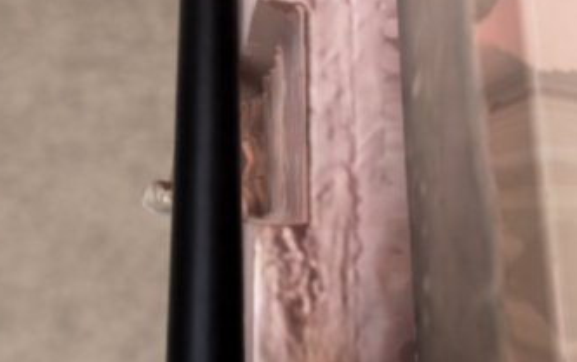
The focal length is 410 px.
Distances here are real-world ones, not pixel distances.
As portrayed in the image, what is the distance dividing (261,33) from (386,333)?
10.3 centimetres

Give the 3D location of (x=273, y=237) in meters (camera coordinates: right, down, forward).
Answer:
(-0.004, 0.015, 0.111)

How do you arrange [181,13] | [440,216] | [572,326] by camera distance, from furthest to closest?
[181,13], [440,216], [572,326]

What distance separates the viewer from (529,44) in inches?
2.90

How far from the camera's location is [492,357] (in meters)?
0.08

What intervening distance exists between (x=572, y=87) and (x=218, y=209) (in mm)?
99

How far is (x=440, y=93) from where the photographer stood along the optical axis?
0.341 ft

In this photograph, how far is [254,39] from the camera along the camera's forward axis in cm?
14.4

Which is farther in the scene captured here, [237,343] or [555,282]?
[237,343]

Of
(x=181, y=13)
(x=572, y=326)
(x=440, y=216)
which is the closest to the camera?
(x=572, y=326)

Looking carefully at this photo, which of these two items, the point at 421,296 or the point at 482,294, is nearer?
the point at 482,294

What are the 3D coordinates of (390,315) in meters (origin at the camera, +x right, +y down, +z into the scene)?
(0.029, 0.038, 0.115)

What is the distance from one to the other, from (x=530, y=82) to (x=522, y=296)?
0.136 ft

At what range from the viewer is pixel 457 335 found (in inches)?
3.81

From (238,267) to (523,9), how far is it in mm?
103

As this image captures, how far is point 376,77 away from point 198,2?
73 mm

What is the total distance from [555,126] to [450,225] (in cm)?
3.6

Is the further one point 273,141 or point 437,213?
point 273,141

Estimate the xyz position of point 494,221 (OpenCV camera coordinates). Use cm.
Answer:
(4.4, 0.9, 8.3)

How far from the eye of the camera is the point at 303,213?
11.4 centimetres

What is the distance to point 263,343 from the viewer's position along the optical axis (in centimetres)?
10.8

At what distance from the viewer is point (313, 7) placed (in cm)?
12.1

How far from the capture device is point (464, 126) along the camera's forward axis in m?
0.09
